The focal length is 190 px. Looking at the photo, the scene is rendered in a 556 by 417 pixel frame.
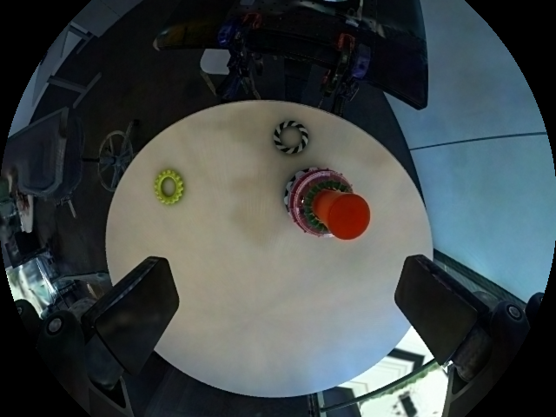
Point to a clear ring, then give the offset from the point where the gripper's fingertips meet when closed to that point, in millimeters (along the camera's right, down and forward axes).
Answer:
(306, 186), offset (29, -49, 149)

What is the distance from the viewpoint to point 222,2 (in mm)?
241

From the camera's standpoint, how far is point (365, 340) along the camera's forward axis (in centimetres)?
40.5

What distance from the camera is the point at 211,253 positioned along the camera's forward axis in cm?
36.9

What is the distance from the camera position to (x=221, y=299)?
1.271ft

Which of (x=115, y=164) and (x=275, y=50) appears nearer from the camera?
(x=275, y=50)

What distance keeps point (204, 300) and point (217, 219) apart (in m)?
0.202

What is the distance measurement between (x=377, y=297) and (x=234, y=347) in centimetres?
38.7

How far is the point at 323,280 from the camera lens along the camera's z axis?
372mm

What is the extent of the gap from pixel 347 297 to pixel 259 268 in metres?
0.209

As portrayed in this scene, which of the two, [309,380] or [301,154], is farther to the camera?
[309,380]

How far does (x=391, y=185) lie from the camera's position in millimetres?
336

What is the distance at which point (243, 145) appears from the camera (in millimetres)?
333

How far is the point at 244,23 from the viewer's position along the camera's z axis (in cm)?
22.5

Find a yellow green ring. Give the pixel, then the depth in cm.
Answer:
[161, 175], 33.4 cm

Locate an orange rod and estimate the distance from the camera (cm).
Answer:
(336, 214), 15.4 cm

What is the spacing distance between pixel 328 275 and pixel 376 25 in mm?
567

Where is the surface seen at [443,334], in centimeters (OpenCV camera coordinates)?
(4.7, 3.6, 3.2)

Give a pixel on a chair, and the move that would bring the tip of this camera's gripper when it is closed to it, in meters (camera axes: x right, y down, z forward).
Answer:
(66, 153), offset (-1.329, -0.369, 0.565)

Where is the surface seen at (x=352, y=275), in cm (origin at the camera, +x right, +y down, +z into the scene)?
(15.7, 14.2, 37.0)

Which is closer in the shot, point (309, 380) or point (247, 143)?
point (247, 143)
